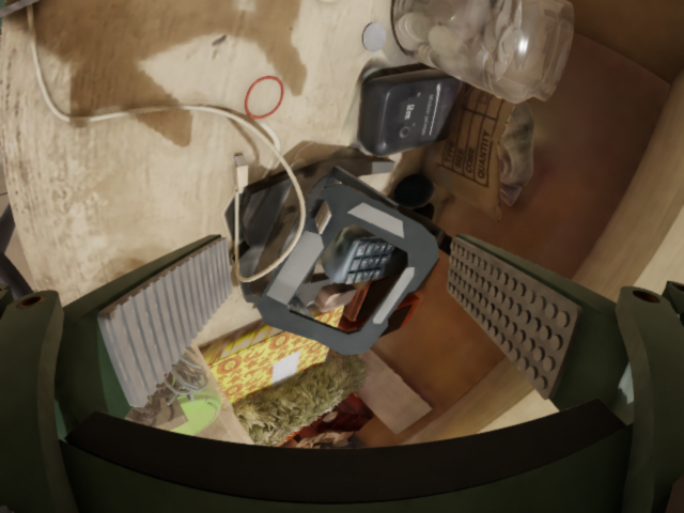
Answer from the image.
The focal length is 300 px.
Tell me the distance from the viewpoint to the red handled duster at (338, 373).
49.1 cm
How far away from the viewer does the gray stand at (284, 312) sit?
26.4 cm
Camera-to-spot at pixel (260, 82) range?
17.3 cm
